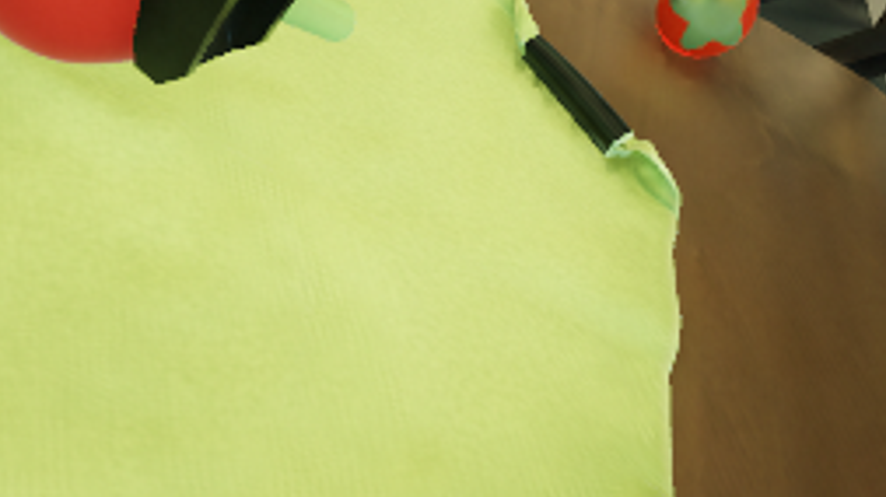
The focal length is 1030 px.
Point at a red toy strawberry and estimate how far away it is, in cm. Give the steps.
Location: (698, 5)
Edge pixels: (654, 8), (756, 8)
Apparent span = 756 - 654 = 102 px
Real span ≈ 3.9 cm
Distance = focal length · real span / apparent span = 1030 · 3.9 / 102 = 39.4 cm
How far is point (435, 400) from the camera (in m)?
0.229
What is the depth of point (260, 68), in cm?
28.4
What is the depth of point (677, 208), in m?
0.326
